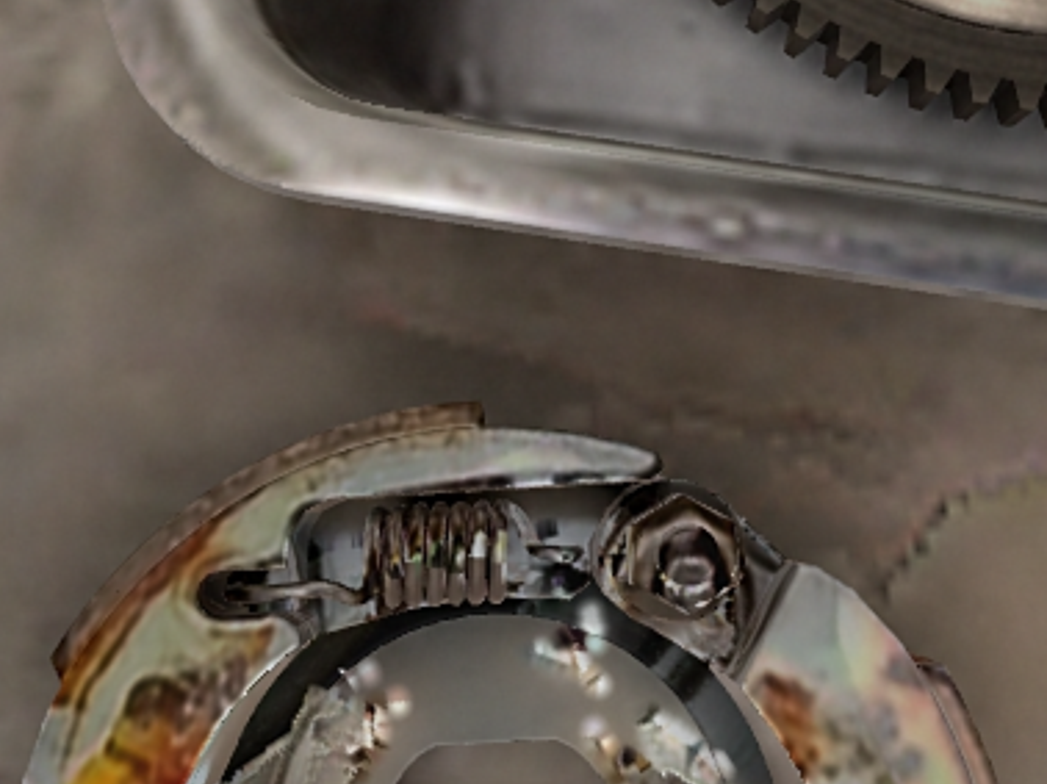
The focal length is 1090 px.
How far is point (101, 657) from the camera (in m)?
0.10
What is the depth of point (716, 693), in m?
0.12
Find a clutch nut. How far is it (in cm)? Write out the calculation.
Position in the image: (649, 547)
Opposite edges: (674, 479), (674, 623)
Size in pixels = 623 - 479 = 144 px
True size: about 1.4 cm
Depth = focal length * true size / size in pixels = 1090 * 1.4 / 144 = 10.6 cm
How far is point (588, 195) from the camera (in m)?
0.09
